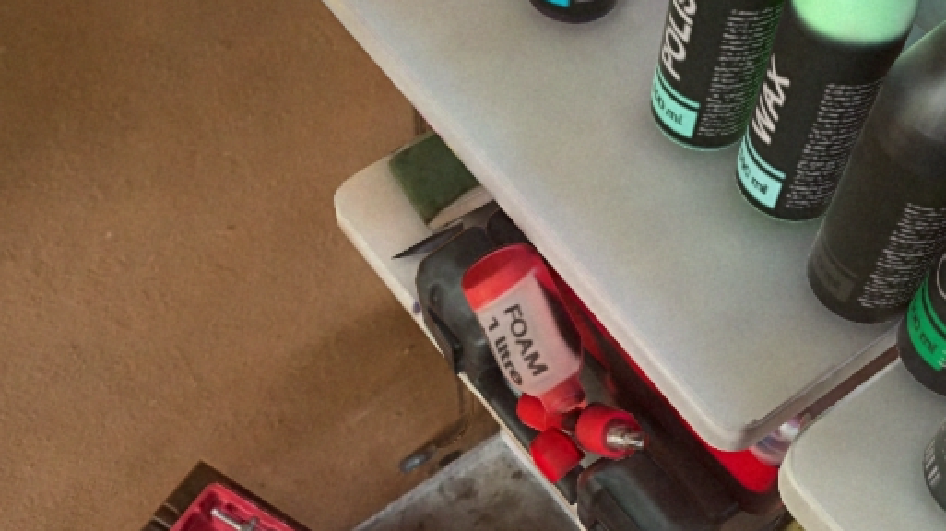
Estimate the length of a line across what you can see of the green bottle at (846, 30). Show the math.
Real size ≈ 6.4 cm
Opposite edges: (782, 9), (903, 49)
Apparent size = √((903 − 782)² + (49 − 9)²) = 127 px
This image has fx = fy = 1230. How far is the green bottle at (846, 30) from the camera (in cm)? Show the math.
Distance from the camera = focal length × real size ÷ apparent size = 1230 × 6.4 ÷ 127 = 62.0 cm
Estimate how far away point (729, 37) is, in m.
0.666
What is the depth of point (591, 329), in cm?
92.1
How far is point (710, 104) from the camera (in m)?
0.715
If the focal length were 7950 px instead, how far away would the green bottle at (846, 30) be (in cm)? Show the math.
Distance from the camera = focal length × real size ÷ apparent size = 7950 × 6.4 ÷ 127 = 400.6 cm
